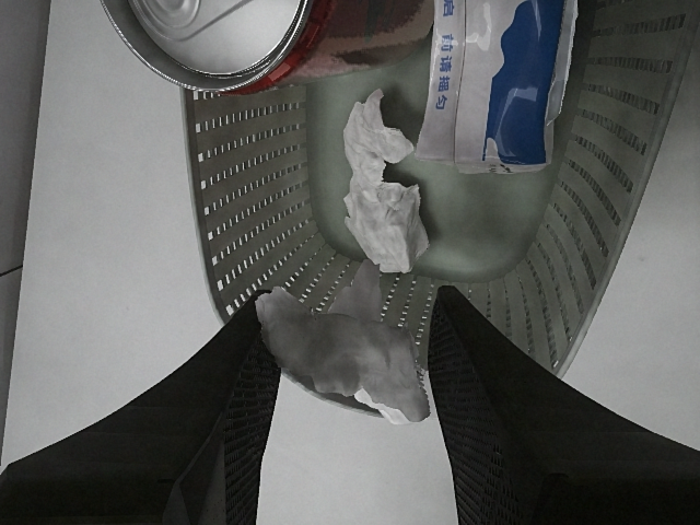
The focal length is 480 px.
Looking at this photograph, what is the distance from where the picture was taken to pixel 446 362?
0.102 m

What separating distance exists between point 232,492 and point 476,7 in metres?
0.122

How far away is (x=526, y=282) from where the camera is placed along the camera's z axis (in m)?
0.236

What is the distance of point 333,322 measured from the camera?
103 millimetres

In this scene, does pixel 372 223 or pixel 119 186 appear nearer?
pixel 372 223

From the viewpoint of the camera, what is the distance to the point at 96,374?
413 millimetres

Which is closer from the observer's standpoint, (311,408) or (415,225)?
(415,225)

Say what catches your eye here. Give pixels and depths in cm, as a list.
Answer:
- crumpled white tissue [392, 242]: 24.2 cm

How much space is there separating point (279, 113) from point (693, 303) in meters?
0.225

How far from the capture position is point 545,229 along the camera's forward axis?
0.232 m

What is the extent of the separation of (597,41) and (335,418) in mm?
275

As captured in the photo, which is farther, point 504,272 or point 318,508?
point 318,508

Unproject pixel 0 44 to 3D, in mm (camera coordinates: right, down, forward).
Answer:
(-204, -127, 278)

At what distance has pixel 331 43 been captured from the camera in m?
0.113

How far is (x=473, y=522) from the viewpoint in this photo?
0.081 metres

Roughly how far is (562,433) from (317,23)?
3.52 inches

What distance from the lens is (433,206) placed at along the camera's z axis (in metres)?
0.254

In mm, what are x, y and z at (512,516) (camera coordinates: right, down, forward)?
(21, 33, 61)
